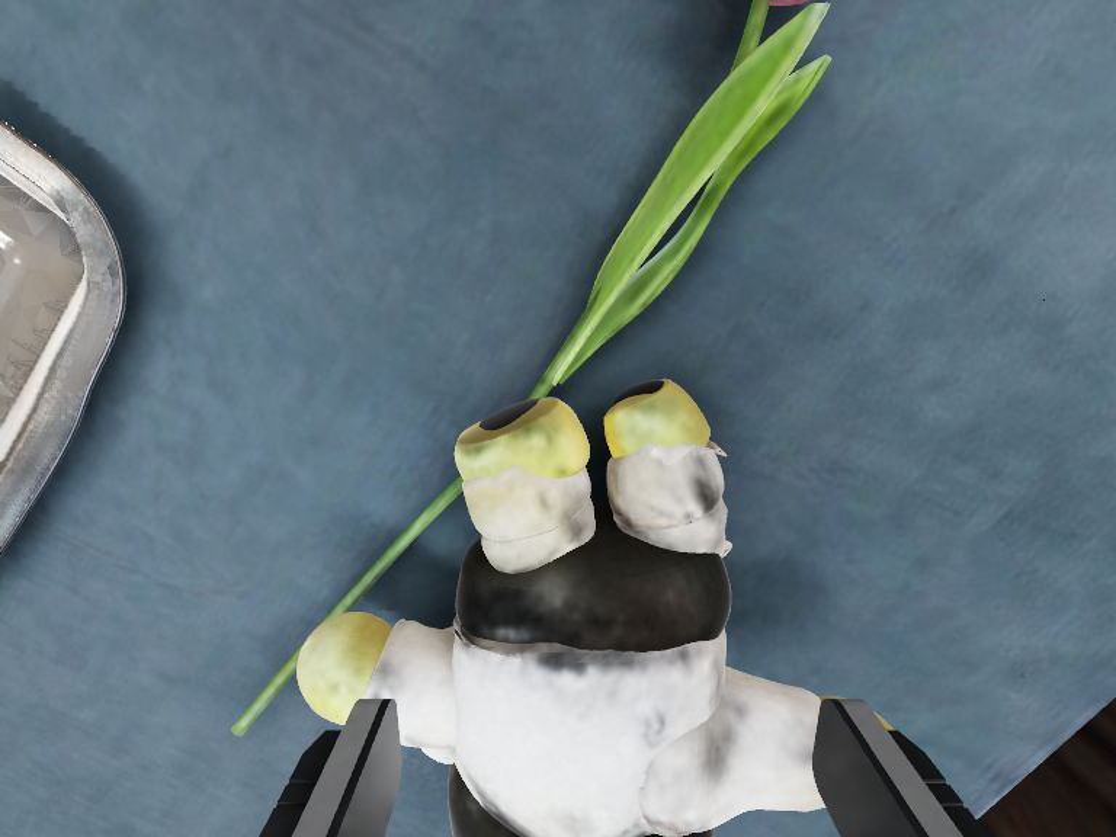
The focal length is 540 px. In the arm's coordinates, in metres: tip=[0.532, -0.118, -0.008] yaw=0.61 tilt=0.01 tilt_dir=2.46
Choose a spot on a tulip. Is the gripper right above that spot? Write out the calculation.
Tulip: pixel (762, 76)
Going straight down, the gripper lands at: (598, 641)
Gap right in the picture ≈ 0.036 m
Gap up in the picture ≈ 0.133 m
Picture right, in the arm's axes = (cos(yaw), sin(yaw)) = (cos(0.61), sin(0.61)) = (0.820, 0.573)
Picture up, in the arm's axes = (-sin(yaw), cos(yaw)) = (-0.573, 0.820)
Move = gap right · picture right + gap up · picture up = 0.036 · (0.820, 0.573) + 0.133 · (-0.573, 0.820) = (-0.047, 0.130) m
Goal = tip + move = (0.532, -0.118) + (-0.047, 0.130) = (0.485, 0.012) m
Distance to move = √((-0.047)² + 0.130²) = 0.138 m
Lined up (within 0.02 m)? 0.138 ≥ 0.02, so no
